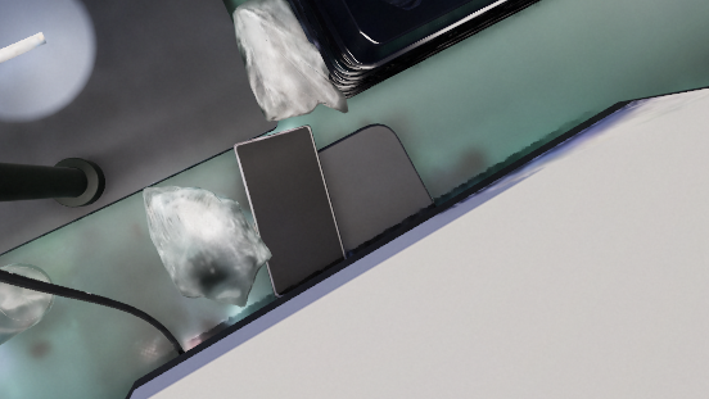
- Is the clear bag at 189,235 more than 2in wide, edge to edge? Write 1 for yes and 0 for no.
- 1
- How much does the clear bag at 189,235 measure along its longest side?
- Roughly 5.1in
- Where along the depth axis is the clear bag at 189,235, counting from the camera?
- Roughly 15.5in
